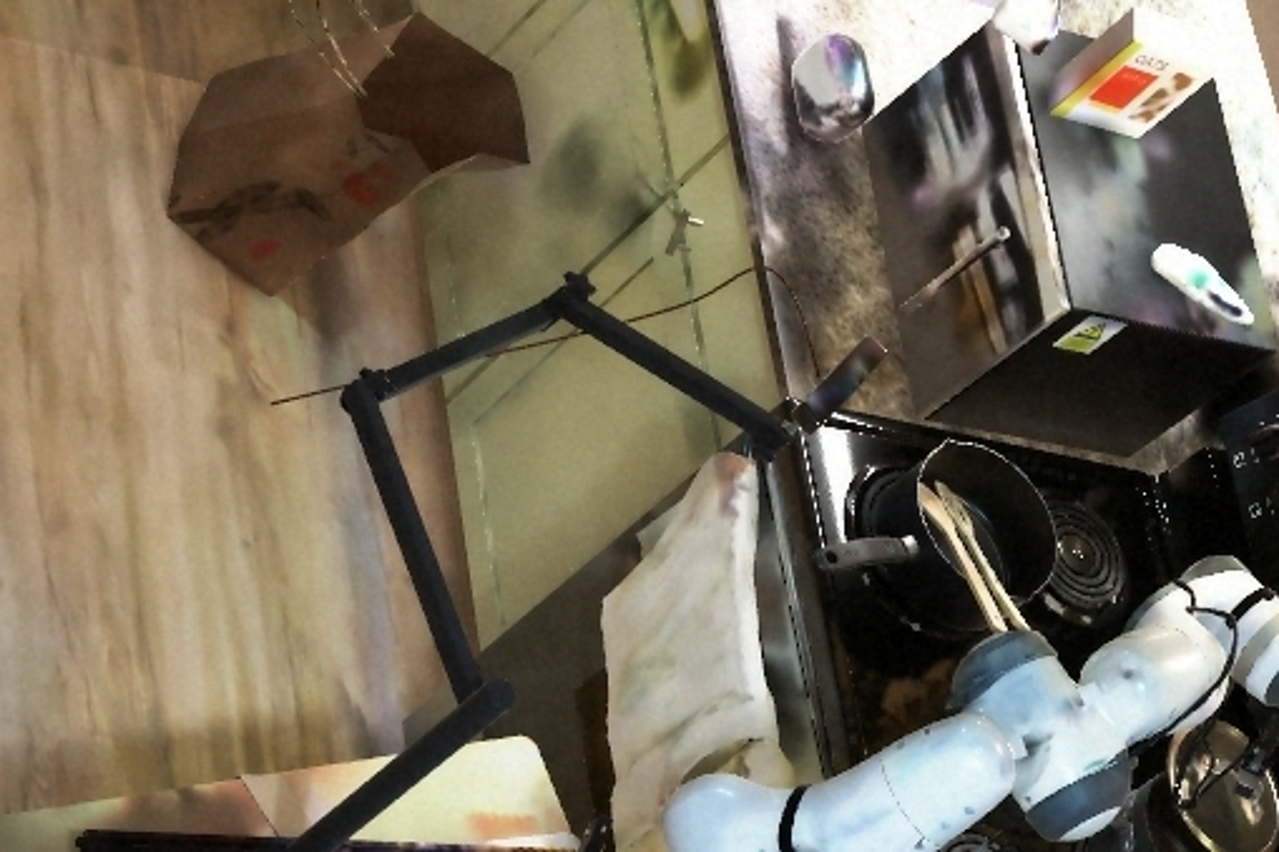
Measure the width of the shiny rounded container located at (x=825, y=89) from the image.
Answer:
0.10 m
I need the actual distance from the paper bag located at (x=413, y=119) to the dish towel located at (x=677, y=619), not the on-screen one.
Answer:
1.16 m
